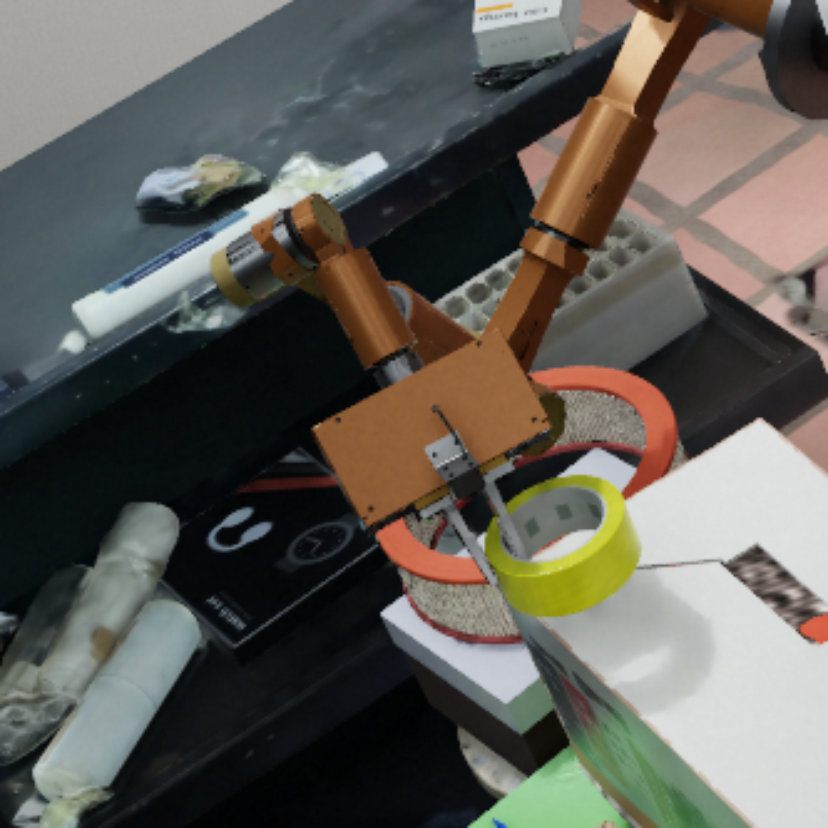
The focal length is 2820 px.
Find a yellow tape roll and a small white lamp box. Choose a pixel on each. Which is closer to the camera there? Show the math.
Yellow tape roll: at (590, 510), depth: about 210.9 cm
Small white lamp box: at (533, 16), depth: about 265.7 cm
Comparison: 210.9 < 265.7
Answer: yellow tape roll
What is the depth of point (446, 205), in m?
3.143
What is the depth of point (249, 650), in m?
2.809
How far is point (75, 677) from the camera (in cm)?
277.7
